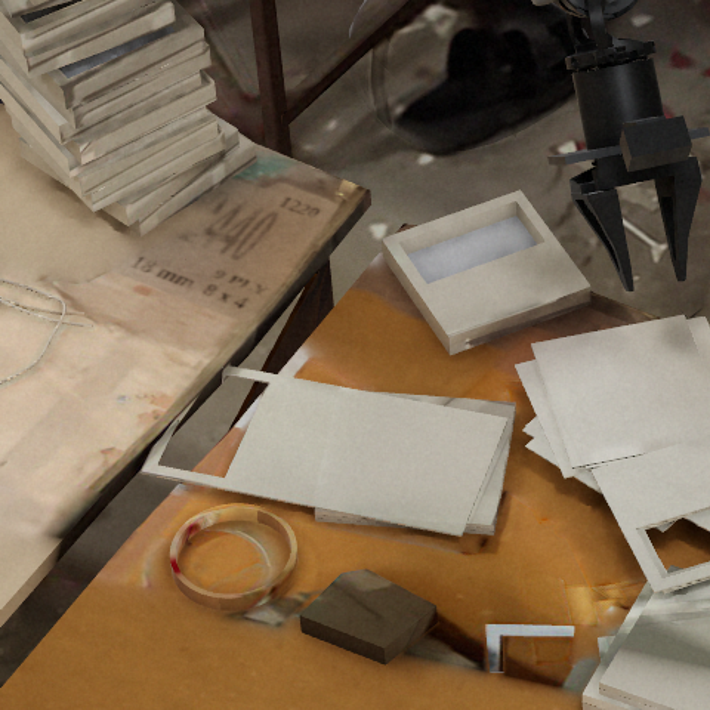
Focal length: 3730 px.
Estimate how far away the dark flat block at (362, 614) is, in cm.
262.9
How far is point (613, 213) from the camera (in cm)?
254.6
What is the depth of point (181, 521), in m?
2.665
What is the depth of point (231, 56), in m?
4.344
